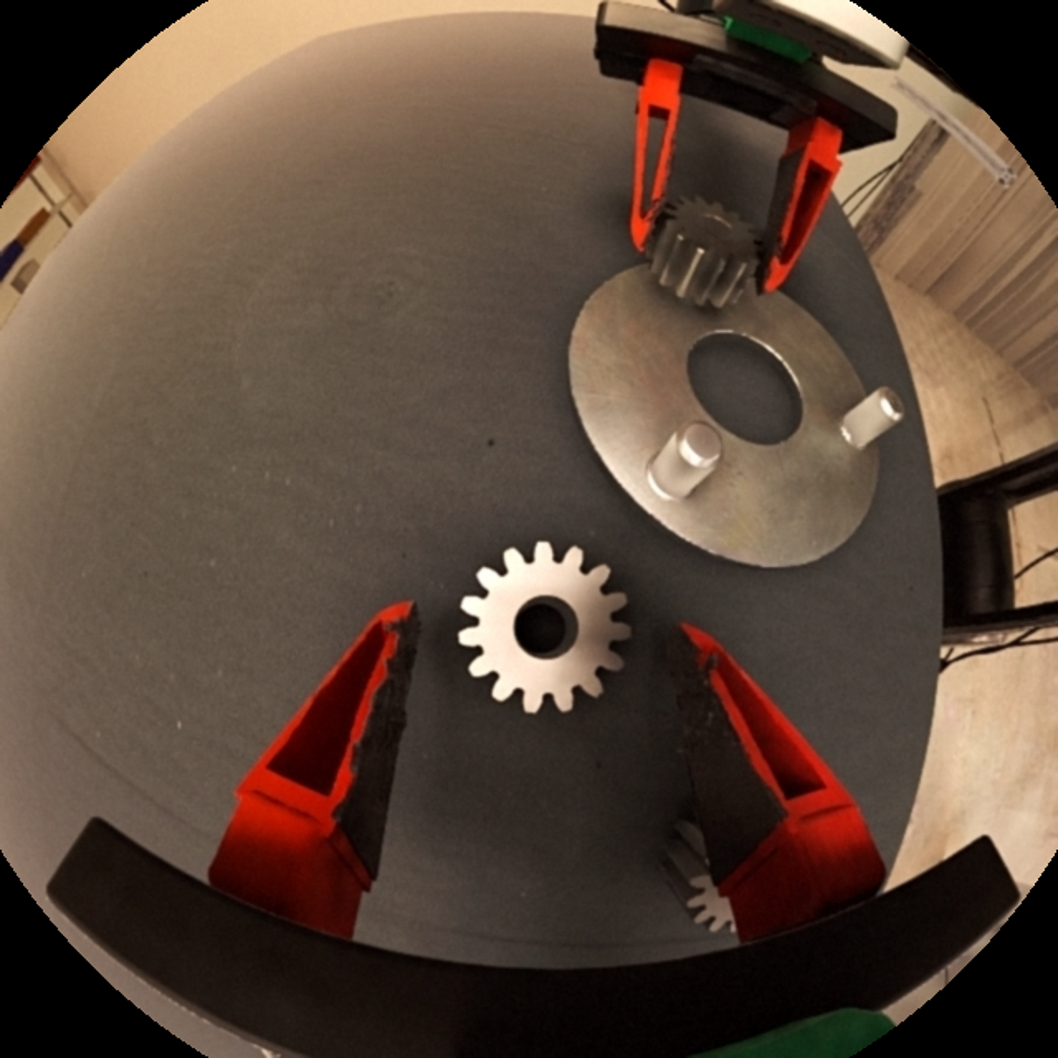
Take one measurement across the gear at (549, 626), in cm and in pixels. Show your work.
True size ≈ 3.8 cm
Opposite edges: (463, 630), (623, 623)
Apparent size = √((623 - 463)² + (630 - 623)²) = 160 px
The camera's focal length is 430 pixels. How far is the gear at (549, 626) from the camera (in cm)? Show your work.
Depth = focal length · true size / apparent size = 430 · 3.8 / 160 = 10.2 cm
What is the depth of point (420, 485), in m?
0.13
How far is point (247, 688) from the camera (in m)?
0.12
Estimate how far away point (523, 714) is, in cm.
11.8
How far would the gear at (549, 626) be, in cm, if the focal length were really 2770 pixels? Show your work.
Depth = focal length · true size / apparent size = 2770 · 3.8 / 160 = 65.8 cm
